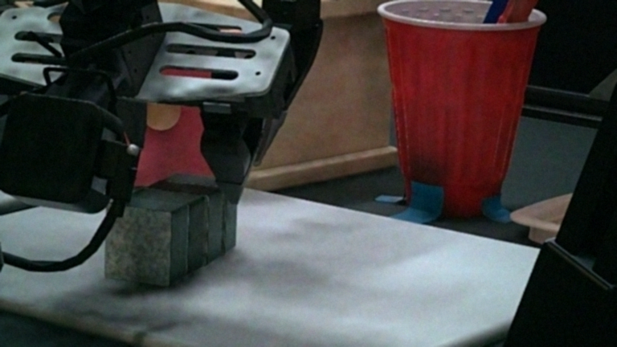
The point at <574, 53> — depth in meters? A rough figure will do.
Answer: about 1.7 m
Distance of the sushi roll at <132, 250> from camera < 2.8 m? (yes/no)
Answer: yes
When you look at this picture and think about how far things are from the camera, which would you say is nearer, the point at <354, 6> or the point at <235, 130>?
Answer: the point at <235, 130>
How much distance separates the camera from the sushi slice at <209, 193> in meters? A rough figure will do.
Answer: about 1.2 m
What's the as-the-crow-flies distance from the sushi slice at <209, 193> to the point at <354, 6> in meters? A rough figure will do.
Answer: about 0.3 m
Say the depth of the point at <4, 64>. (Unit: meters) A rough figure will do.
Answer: about 1.1 m
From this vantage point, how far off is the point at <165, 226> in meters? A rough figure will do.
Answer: about 1.2 m
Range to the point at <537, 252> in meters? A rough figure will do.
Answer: about 1.3 m
